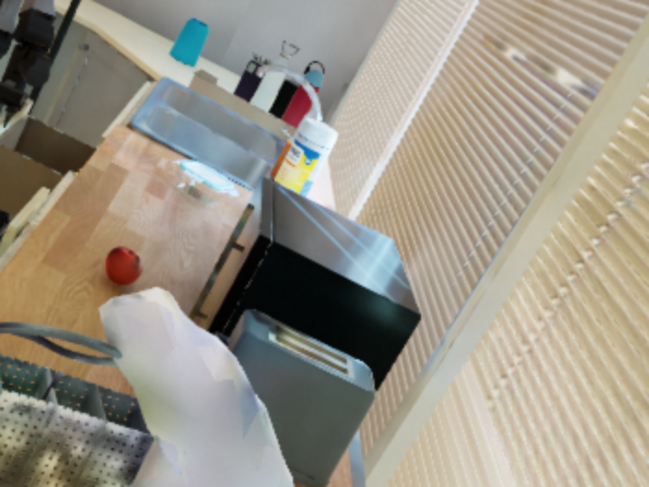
From the viewpoint of this photo, point 212,126 is 12.5 ft away.
The camera is separated from the perforated basket at 67,449 by 3.9 ft.
Of the two, the wipes canister at 319,147 and the white plastic bag at 191,382, the one nearest the camera is the white plastic bag.
Depth-wise, point 97,110 exceeds point 336,247 by 7.3 ft.
